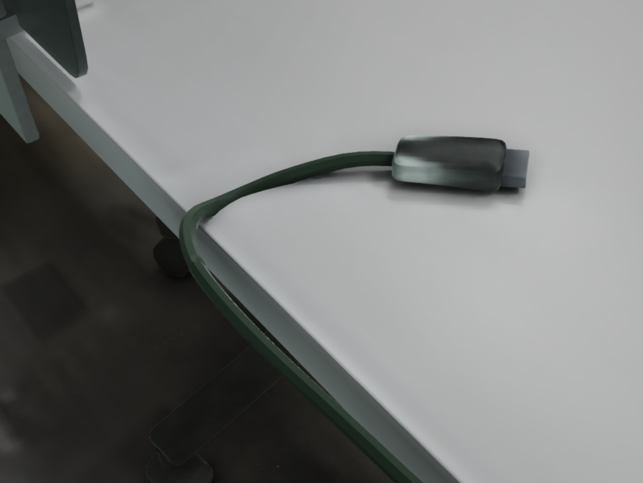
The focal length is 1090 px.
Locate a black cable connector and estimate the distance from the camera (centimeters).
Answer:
(443, 162), 41.4 centimeters

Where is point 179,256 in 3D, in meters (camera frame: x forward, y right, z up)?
(1.522, -0.199, -0.021)

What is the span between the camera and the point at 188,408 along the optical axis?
4.066ft

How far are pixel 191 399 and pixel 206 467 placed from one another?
0.270 ft

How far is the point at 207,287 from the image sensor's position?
364 millimetres

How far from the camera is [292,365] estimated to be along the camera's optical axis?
0.336m

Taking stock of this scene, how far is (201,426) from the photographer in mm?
1221

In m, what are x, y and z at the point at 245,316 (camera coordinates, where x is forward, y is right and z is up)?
(0.352, -0.024, -0.024)

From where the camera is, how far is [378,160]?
42.7 cm

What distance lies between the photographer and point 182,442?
3.976ft

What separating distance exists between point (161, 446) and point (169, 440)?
0.43 inches

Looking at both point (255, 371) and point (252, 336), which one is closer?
point (252, 336)

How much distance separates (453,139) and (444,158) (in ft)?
0.036

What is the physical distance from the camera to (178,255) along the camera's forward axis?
1.521 m

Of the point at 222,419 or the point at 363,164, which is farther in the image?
the point at 222,419

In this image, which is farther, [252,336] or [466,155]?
[466,155]

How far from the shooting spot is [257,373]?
1252 mm
